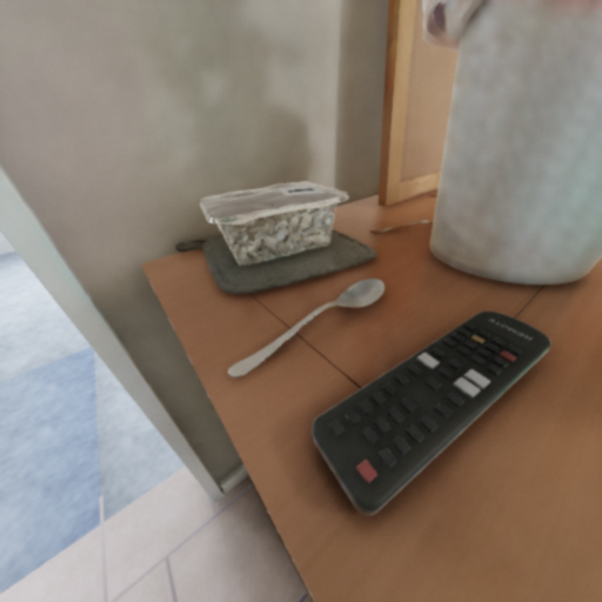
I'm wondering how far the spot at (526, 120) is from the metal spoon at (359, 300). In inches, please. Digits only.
7.4
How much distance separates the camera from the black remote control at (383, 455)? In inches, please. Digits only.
4.3
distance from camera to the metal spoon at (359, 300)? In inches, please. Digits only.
9.6
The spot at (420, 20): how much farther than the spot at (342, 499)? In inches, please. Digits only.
11.5
